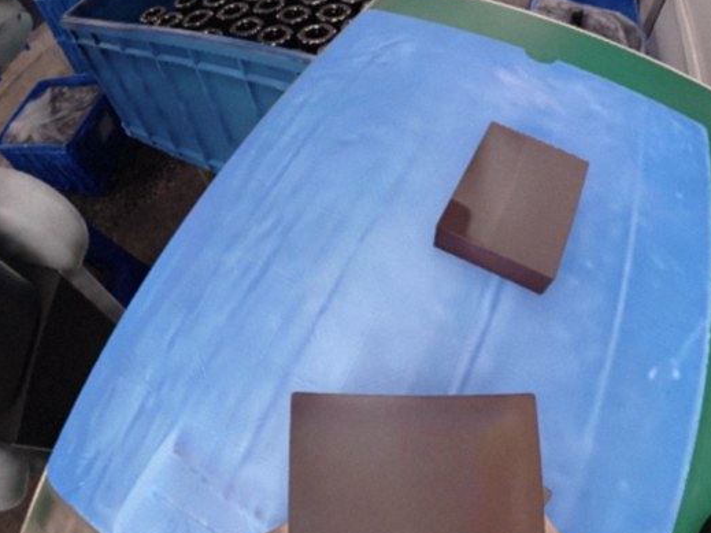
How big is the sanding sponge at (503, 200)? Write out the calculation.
Actual span ~ 7.2 cm
Edges: (459, 180), (569, 230)
Span in the image = sqrt((569 - 459)**2 + (230 - 180)**2) = 121 px
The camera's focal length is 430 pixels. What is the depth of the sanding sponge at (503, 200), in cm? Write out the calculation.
Distance = focal length * actual span / span in the image = 430 * 7.2 / 121 = 25.6 cm
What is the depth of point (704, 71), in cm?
98.8
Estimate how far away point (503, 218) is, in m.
0.242
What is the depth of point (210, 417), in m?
0.216
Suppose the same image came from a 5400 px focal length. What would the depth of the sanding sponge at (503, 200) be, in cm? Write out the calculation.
Distance = focal length * actual span / span in the image = 5400 * 7.2 / 121 = 321.3 cm
